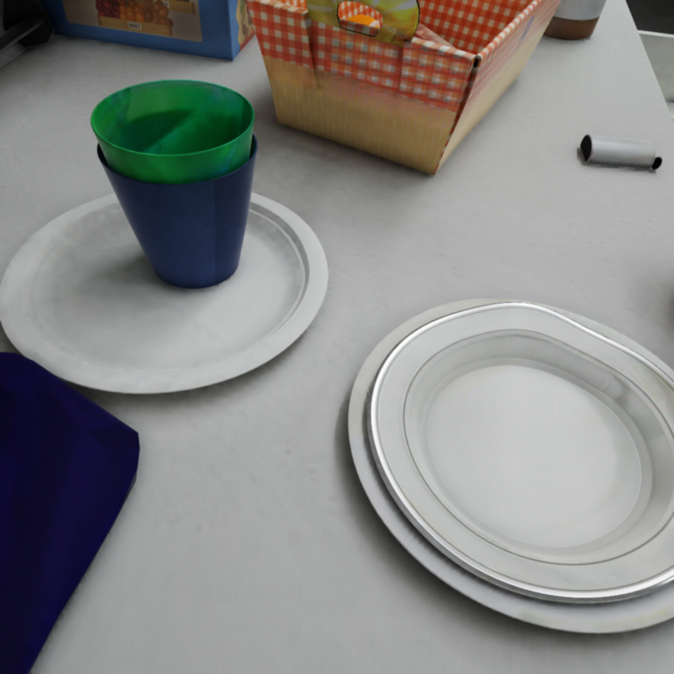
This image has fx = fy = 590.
Between the small white cylinder at (597, 150) and the white plate at (505, 459), which is nearer the lens? -> The white plate sits closer.
The dark blue cup at (183, 217) and the spot at (239, 250): which one is nearer to the camera? -> The closer one is the dark blue cup at (183, 217).
Need depth of the green cup at (134, 128) from the camera. -> 324 millimeters, roughly.
Tell me: the spot at (69, 121) or the spot at (495, 425), which is nearer the camera? -> Closer: the spot at (495, 425)
Is the spot at (508, 298) located more distant from the camera compared to the spot at (152, 364)? -> Yes
